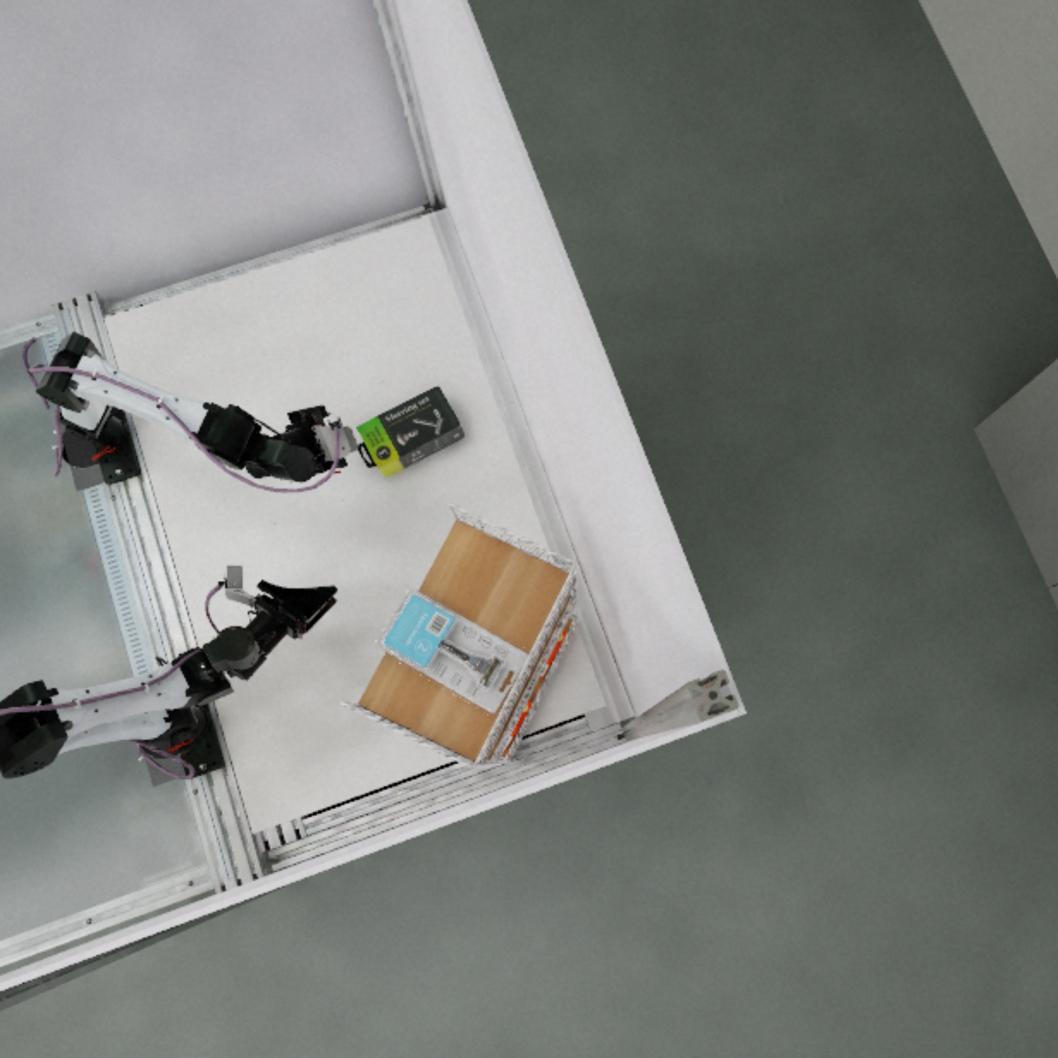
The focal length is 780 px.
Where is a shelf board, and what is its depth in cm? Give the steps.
Pixel: (467, 566)
Edge pixels: (475, 619), (512, 545)
Size in the image = √((512 - 475)² + (619 - 545)²) = 83 px
Actual size ≈ 11.7 cm
Depth = focal length × actual size / size in the image = 780 × 11.7 / 83 = 110.0 cm
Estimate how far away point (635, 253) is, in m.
2.469
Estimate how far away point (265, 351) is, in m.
1.589
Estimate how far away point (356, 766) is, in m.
1.460
